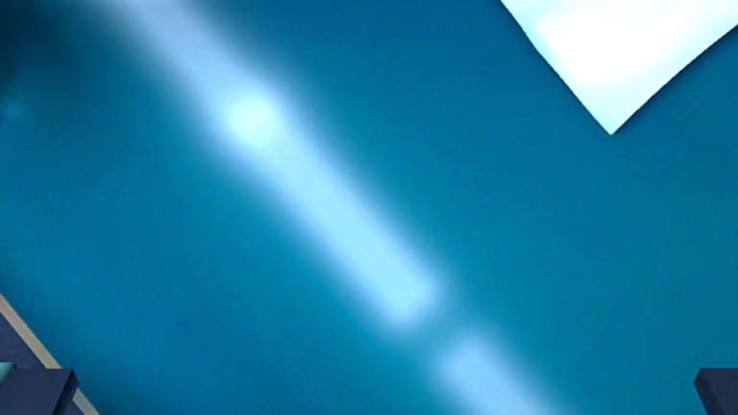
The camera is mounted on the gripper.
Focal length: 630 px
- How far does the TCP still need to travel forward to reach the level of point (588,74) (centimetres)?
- Around 17.4 cm forward.
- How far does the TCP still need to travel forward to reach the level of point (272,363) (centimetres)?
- Around 9.7 cm forward.
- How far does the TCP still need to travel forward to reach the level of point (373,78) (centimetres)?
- Around 17.7 cm forward.
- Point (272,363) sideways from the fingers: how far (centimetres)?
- 4.1 cm left, more or less.
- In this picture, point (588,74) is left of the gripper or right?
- Right, judging by the image.
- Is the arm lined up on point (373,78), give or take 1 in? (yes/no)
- No.
